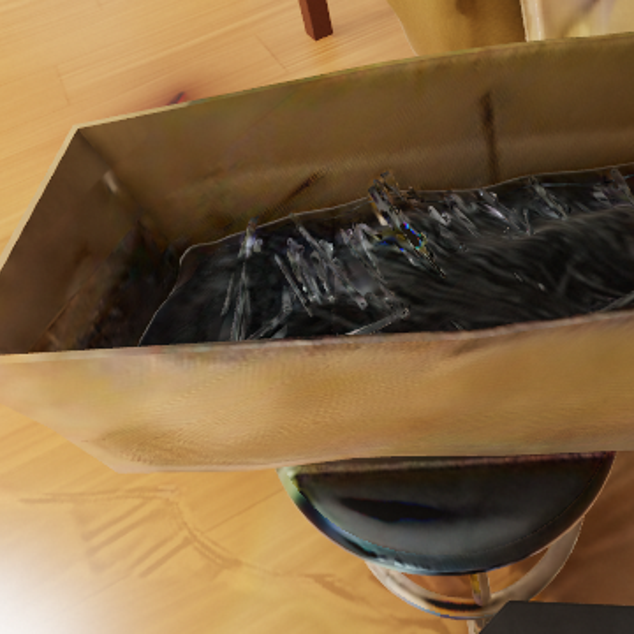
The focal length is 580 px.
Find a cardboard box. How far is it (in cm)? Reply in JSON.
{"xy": [88, 388], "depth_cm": 27.7}
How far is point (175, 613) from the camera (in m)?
0.581
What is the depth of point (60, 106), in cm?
119.1
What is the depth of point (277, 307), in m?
0.381
